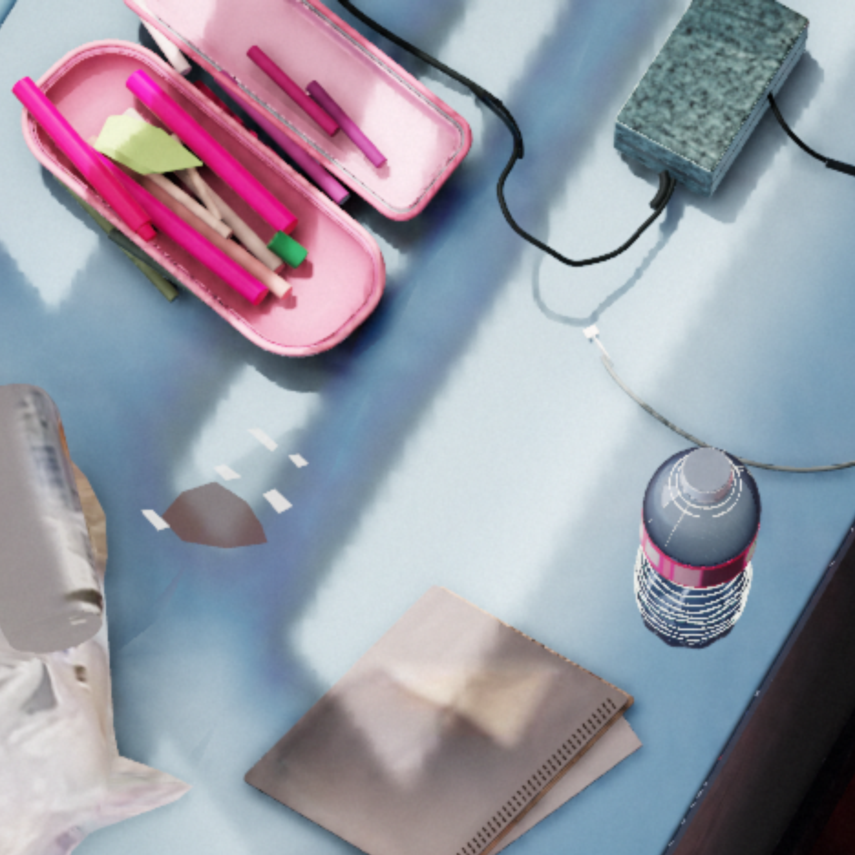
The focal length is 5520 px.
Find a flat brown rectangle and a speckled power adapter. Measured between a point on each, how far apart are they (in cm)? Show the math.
Flat brown rectangle: at (437, 689), depth ≈ 313.1 cm
Speckled power adapter: at (713, 83), depth ≈ 323.7 cm
Gap in the image plane ≈ 38.9 cm
Depth gap = 323.7 − 313.1 = 10.6 cm
Distance = √(gap in the image plane² + depth gap²) = √(38.9² + 10.6²) = 40.3 cm
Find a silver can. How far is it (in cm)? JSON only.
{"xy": [44, 501], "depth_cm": 304.8}
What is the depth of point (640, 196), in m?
3.252
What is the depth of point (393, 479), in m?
3.182
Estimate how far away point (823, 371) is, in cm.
321.9
